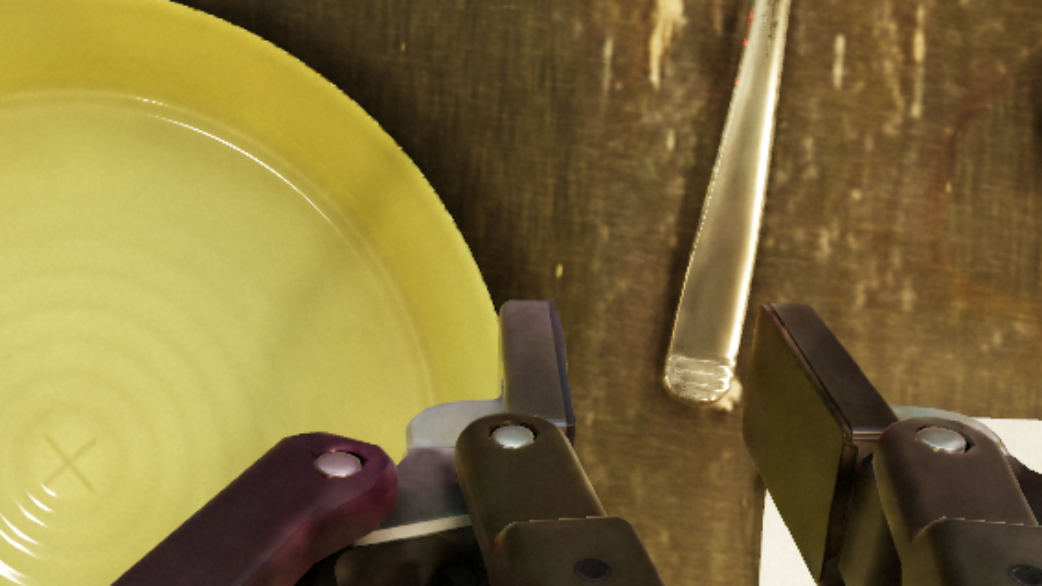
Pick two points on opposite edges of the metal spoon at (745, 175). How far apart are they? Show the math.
Physical size ≈ 1.1 cm
Edge pixels: (713, 169), (768, 180)
Size in pixels = √((768 − 713)² + (180 − 169)²) = 56 px
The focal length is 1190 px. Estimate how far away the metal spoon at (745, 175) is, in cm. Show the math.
Distance from the camera = focal length × physical size / size in pixels = 1190 × 1.1 / 56 = 23.4 cm
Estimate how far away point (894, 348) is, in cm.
24.0
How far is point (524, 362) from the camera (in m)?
0.145
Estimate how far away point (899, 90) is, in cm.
23.9
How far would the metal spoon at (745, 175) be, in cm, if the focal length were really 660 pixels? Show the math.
Distance from the camera = focal length × physical size / size in pixels = 660 × 1.1 / 56 = 13.0 cm
